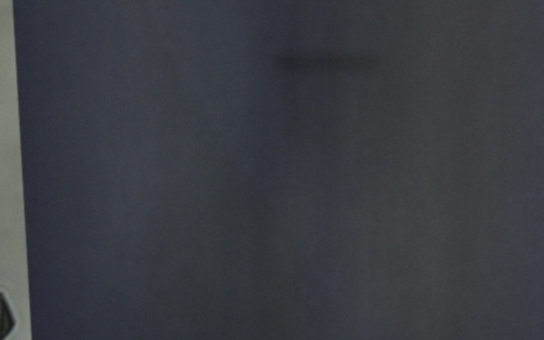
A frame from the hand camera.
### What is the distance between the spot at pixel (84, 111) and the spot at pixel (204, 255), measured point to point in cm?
roughly 1.5 cm

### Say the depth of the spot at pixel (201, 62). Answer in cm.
roughly 6.4 cm

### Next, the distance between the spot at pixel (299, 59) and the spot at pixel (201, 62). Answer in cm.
roughly 0.8 cm

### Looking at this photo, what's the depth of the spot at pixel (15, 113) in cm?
roughly 50.2 cm

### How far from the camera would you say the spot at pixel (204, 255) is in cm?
roughly 6.7 cm

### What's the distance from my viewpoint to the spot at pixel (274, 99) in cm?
roughly 6.5 cm

